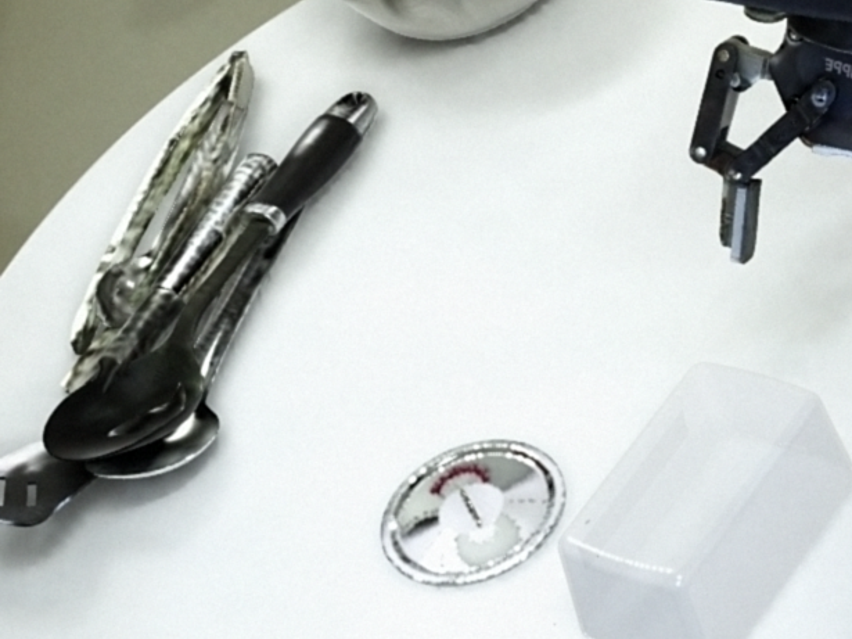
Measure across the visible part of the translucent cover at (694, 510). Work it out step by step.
True size ≈ 10.1 cm
Endpoints: (620, 457), (789, 579)
Size in pixels = sqrt((789 - 620)^2 + (579 - 457)^2) = 208 px
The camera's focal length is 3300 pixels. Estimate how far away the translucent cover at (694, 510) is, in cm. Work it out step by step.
Depth = focal length * true size / size in pixels = 3300 * 10.1 / 208 = 160.2 cm
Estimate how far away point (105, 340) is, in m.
1.87
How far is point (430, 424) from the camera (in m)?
1.76
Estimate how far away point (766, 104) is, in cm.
187.0
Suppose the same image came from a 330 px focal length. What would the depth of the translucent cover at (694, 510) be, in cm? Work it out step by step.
Depth = focal length * true size / size in pixels = 330 * 10.1 / 208 = 16.0 cm
